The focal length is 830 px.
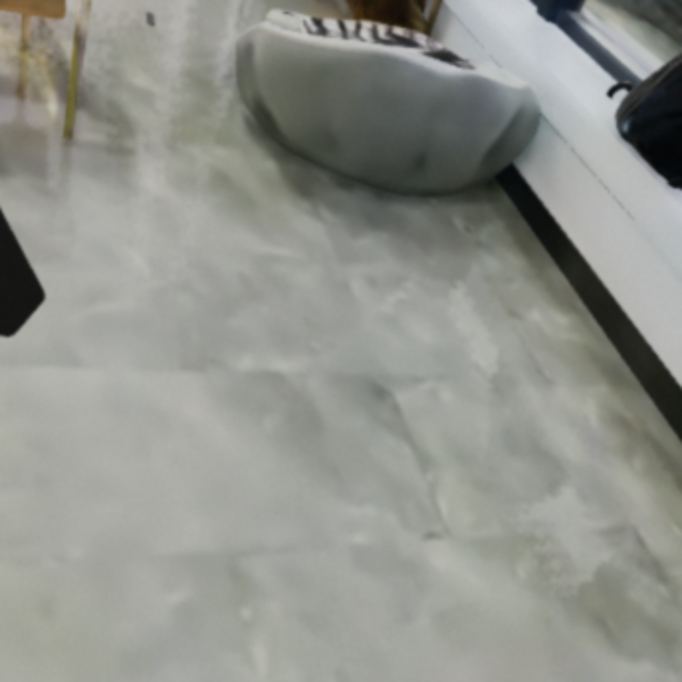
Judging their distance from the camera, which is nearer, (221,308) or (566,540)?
(566,540)

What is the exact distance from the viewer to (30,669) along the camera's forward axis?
3.643 feet

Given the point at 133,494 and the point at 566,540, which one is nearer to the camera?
the point at 133,494

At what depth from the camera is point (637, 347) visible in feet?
6.574

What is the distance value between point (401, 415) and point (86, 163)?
1.020m

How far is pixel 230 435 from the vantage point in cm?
150.4

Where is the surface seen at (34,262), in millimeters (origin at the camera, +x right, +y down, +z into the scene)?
(-627, -161, 1705)

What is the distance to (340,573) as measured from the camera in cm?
134.9

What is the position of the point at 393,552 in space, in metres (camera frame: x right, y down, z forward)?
(0.089, 0.353, 1.411)

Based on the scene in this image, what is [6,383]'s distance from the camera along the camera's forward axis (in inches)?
57.07

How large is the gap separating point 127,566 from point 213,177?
1175mm

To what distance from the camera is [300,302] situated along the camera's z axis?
1.855 meters

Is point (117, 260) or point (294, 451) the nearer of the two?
point (294, 451)

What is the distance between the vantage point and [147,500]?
1352mm

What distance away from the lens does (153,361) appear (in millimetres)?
1587

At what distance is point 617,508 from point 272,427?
27.56 inches

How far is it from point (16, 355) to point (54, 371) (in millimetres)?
74

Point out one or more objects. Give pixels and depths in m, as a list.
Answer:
- grey bean bag chair (421, 100): 2.119 m
